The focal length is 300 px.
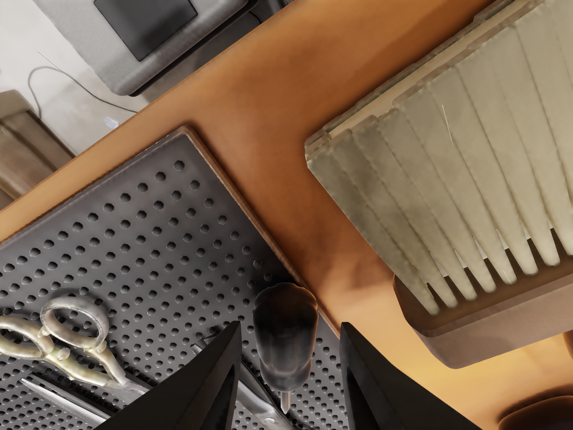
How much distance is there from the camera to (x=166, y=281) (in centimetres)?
12.5

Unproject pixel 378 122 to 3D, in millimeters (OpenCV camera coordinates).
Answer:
(20, -21, 67)

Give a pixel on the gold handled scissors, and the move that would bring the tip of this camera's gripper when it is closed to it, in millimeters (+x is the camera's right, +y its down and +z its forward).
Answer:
(130, 393), offset (-83, 47, 41)

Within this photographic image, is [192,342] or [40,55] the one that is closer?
[192,342]

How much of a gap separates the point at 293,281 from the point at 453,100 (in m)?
0.087

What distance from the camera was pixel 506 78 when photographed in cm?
6.0

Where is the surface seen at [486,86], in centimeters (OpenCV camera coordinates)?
(4.1, -2.6, 6.1)

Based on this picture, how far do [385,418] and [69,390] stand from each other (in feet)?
0.582

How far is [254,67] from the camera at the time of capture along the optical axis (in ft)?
0.281

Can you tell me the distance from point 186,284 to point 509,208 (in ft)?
0.376

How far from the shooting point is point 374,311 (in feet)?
0.457

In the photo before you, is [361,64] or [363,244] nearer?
[361,64]

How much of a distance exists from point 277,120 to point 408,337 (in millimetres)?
124

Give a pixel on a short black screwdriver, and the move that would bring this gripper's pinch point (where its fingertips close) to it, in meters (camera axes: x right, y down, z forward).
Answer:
(281,313), offset (-0.003, -0.011, -0.008)

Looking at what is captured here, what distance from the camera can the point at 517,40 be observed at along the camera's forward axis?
0.188ft

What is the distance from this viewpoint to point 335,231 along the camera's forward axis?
4.55 inches

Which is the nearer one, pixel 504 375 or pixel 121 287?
pixel 121 287

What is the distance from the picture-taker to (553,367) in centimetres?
16.2

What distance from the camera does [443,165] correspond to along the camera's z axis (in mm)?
69
